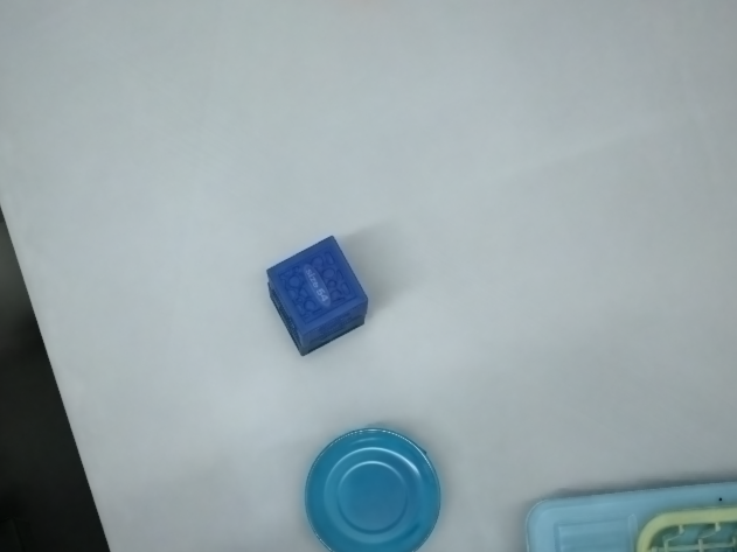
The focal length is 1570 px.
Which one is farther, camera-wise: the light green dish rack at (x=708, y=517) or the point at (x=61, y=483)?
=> The point at (x=61, y=483).
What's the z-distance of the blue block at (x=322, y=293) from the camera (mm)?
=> Roughly 1093 mm.
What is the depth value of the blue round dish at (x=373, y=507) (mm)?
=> Roughly 1126 mm.
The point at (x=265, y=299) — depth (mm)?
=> Roughly 1201 mm.
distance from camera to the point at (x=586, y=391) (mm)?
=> Roughly 1192 mm.
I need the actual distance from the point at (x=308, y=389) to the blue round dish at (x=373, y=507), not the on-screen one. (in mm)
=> Roughly 112 mm.
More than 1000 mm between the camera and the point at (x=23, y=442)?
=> Yes.
